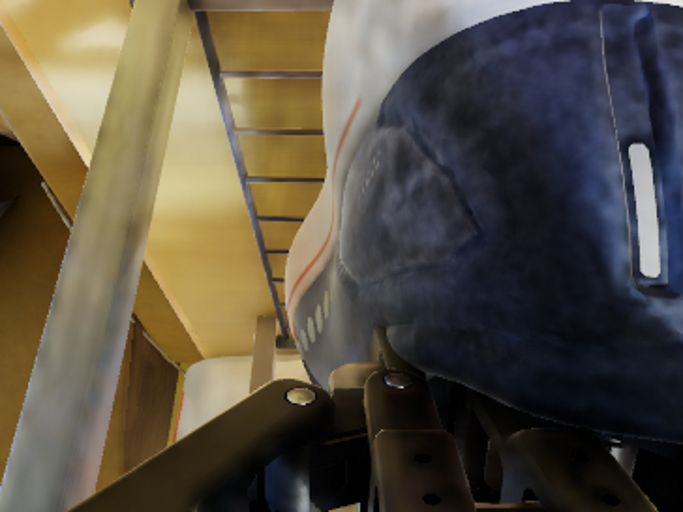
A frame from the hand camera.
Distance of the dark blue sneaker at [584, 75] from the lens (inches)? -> around 4 inches
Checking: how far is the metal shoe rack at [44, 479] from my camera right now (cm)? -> around 13 centimetres
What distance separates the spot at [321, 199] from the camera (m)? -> around 0.24 metres
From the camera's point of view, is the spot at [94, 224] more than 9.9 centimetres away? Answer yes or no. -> yes
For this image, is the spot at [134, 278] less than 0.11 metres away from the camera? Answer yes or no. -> no
